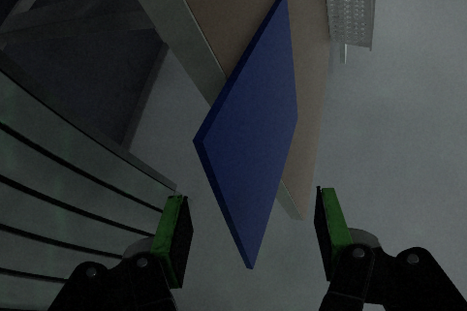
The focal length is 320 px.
**Question:** How far must you still advance to be level with the blue square panel (cm)? Round it. Leave out the unit.
**Answer:** 3

**Question:** For alignment with point 127,168, would you move the gripper left or right?
**Answer:** left

**Question:** Which side would I find point 26,158 on relative to my fingers, left or right?
**Answer:** left

